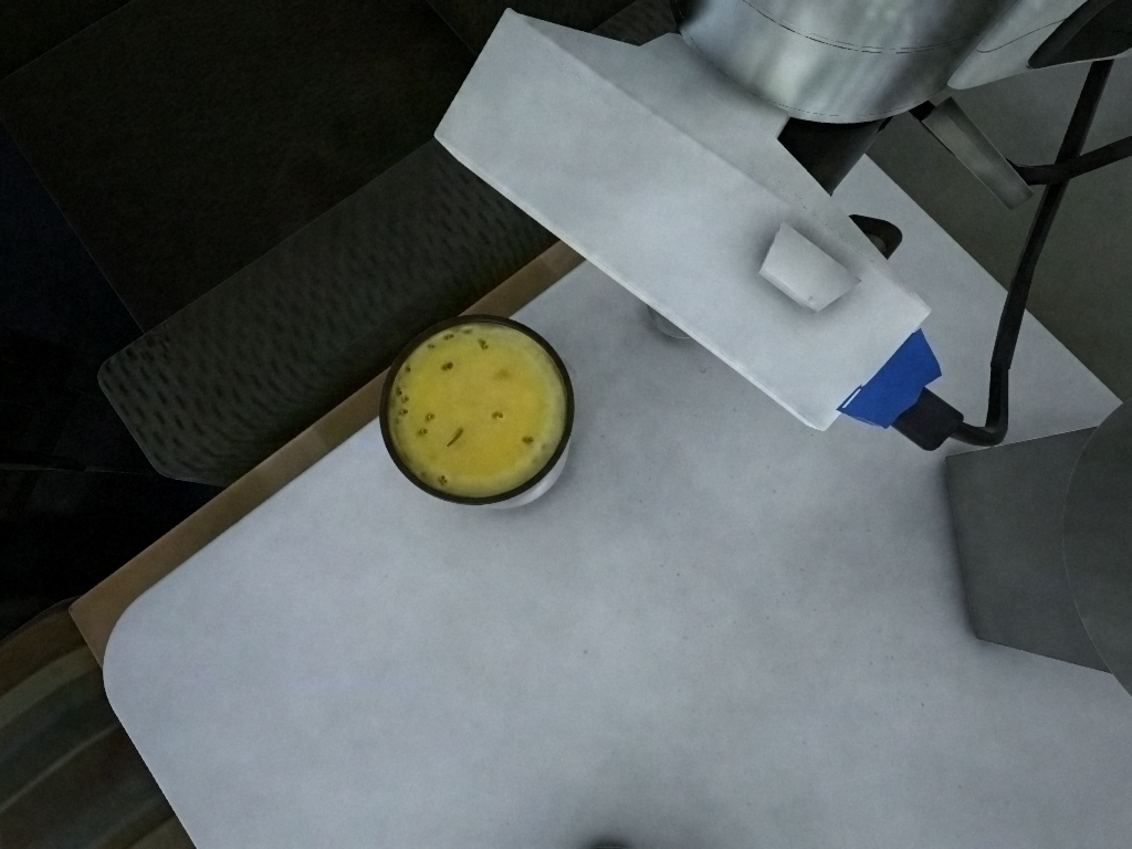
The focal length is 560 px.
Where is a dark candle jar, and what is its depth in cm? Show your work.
Position in the image: (481, 438)
Opposite edges: (381, 393), (572, 425)
Apparent size = sqrt((572 - 381)^2 + (425 - 393)^2) = 194 px
Actual size: about 8.8 cm
Distance = focal length * actual size / apparent size = 560 * 8.8 / 194 = 25.4 cm
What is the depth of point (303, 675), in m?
0.327
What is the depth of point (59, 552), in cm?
100.7
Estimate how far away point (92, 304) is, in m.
1.100
